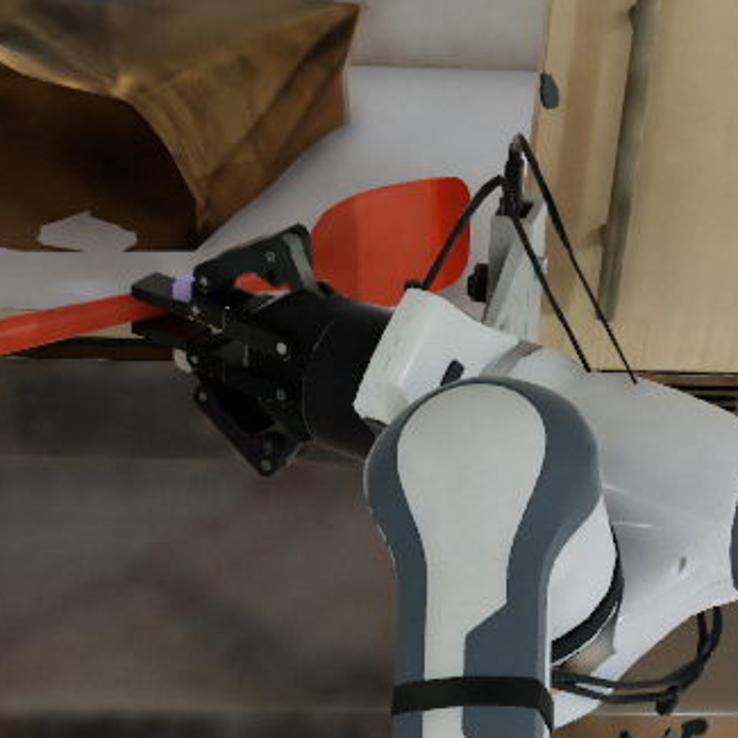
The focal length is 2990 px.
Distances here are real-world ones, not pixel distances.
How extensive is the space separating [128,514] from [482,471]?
42.2 cm

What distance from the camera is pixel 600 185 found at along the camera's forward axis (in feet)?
5.115

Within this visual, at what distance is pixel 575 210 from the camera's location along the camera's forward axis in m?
1.567

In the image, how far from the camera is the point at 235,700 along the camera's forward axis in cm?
156.1

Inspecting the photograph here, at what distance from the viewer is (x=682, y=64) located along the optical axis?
59.93 inches

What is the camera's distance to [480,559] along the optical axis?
4.013 ft

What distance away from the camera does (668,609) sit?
1327 mm

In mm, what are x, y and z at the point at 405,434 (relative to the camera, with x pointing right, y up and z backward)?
(15, -28, -1263)

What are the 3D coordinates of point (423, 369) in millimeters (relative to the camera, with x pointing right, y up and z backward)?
(25, 0, -1358)

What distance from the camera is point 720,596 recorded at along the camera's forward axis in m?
1.339

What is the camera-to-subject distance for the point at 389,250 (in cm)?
160.0

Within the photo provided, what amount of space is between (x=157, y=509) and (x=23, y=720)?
0.142 metres
